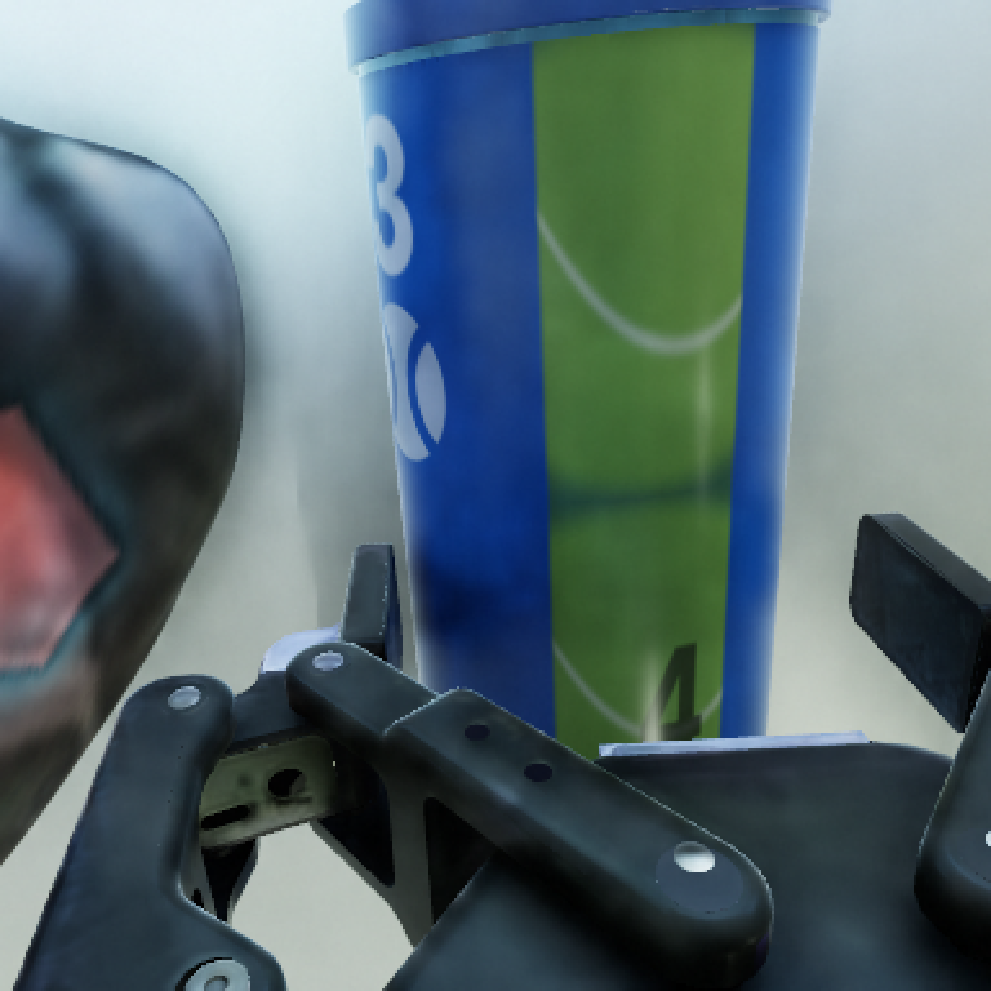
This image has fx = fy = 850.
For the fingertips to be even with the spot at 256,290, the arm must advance 33 mm.
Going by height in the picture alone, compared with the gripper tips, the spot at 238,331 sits higher.
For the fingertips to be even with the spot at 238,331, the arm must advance 26 mm.
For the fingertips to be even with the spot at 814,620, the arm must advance 31 mm.
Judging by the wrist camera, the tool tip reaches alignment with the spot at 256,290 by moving up.
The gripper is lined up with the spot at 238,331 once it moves 77 mm left and 39 mm up.
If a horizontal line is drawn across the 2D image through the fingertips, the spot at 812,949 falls below it.
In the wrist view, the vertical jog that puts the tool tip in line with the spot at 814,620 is 34 mm down.
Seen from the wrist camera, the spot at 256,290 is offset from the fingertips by 74 mm left.
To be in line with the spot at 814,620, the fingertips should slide 60 mm right.
